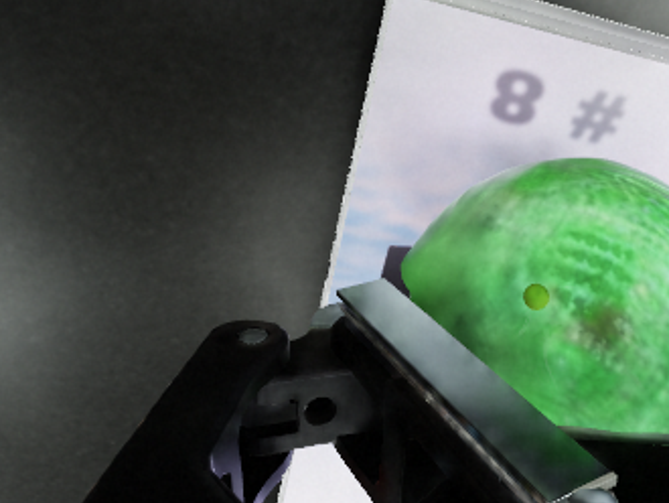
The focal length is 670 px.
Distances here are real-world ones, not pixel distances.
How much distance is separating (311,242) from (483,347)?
0.100 meters

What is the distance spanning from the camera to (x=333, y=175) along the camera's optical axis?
0.202m

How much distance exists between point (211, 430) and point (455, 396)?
0.033m

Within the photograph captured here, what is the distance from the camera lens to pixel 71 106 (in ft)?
0.648

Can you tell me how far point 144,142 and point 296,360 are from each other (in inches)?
4.20

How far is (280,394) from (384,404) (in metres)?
0.020

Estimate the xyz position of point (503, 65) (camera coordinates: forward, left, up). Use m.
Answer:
(0.172, -0.045, 0.049)

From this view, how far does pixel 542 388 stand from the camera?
0.115 meters

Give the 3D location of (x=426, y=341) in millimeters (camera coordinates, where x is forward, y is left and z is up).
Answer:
(99, -14, -14)

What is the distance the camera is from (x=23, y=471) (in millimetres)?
261

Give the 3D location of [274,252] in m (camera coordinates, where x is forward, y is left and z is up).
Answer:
(0.215, 0.017, 0.000)

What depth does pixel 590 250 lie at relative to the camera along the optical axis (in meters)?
0.116

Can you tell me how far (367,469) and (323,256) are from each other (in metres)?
0.107

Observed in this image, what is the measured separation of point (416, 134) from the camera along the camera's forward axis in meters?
0.182

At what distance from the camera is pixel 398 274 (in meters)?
0.144

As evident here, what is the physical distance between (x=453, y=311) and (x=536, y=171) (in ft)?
0.113

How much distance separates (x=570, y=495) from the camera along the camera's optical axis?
69 millimetres

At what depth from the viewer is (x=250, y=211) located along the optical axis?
0.685 feet
